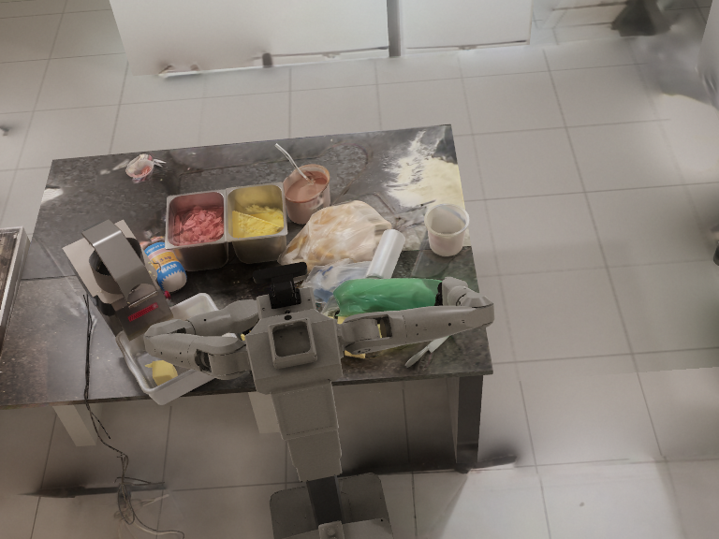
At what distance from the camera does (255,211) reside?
4186 mm

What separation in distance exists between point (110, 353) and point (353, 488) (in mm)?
1208

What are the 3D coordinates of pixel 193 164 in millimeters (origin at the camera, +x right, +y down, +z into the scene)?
(-826, -524, 4514)

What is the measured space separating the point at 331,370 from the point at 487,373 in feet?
3.685

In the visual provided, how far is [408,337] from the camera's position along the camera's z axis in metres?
2.954

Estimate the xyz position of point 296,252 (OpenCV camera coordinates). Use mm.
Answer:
(-277, -76, 3985)

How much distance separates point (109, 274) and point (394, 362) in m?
1.179

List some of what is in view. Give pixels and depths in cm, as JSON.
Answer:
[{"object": "grey metal machine", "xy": [113, 246], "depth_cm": 341.3}, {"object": "white cylinder", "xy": [389, 253], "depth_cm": 391.5}, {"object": "white plastic bucket", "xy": [453, 226], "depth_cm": 407.1}]

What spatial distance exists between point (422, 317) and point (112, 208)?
6.595 feet

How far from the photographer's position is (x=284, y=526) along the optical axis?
3.912 metres

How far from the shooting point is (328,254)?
3.939 meters

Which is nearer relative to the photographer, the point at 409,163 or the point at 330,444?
the point at 330,444

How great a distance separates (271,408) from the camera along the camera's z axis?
434.2 centimetres

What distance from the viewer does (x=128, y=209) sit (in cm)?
433.5

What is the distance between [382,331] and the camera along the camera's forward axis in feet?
9.832

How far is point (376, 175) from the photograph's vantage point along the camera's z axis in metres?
4.378

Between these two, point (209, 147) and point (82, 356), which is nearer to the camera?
point (82, 356)

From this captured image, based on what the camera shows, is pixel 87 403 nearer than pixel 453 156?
Yes
